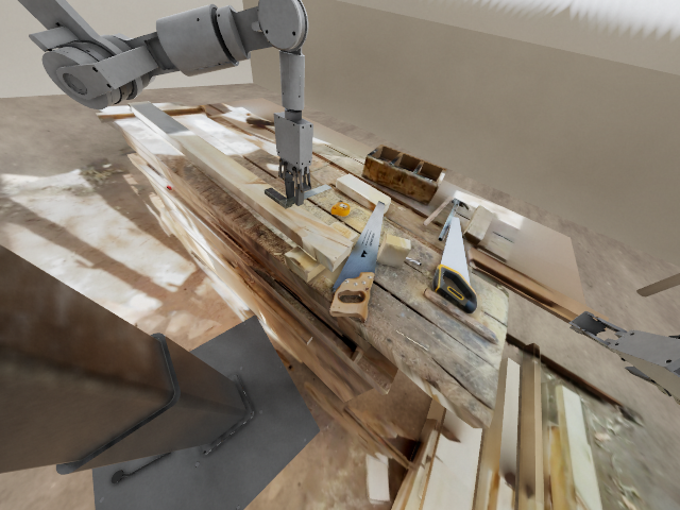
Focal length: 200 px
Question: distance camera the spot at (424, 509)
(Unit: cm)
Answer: 75.9cm

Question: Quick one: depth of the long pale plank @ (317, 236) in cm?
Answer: 58.8cm

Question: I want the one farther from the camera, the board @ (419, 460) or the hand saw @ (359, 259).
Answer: the board

